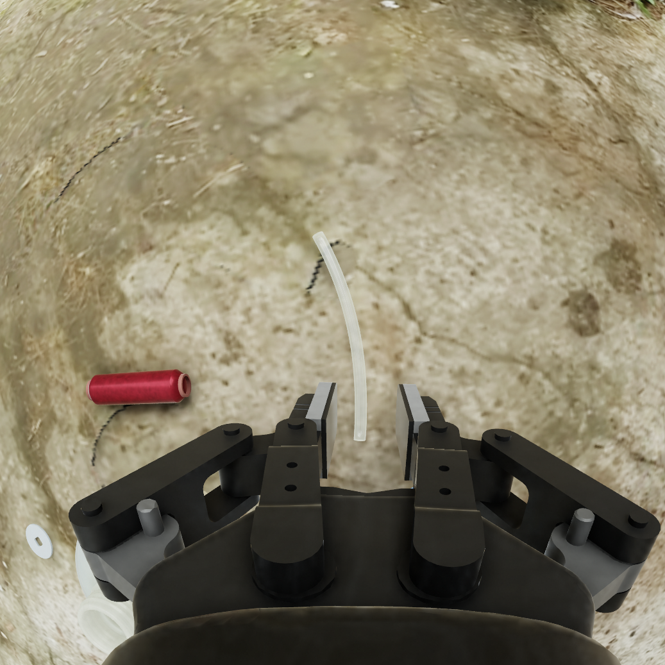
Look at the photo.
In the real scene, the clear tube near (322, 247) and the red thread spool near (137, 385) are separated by 106mm, point to point.
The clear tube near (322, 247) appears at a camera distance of 178mm.
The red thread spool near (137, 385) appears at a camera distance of 172mm.
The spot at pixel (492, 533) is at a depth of 69mm.
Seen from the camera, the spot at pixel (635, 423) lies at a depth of 169mm.
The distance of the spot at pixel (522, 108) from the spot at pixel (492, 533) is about 206mm.
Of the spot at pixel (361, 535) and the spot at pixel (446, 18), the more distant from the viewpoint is the spot at pixel (446, 18).
